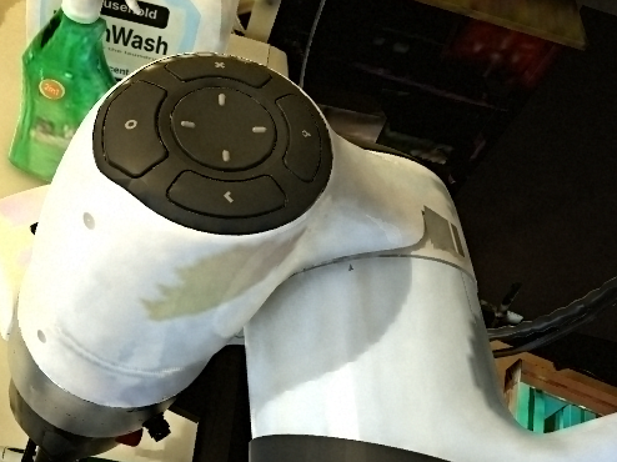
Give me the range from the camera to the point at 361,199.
About 23.3 cm

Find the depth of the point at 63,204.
About 21.0 cm

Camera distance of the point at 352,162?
About 23.6 cm

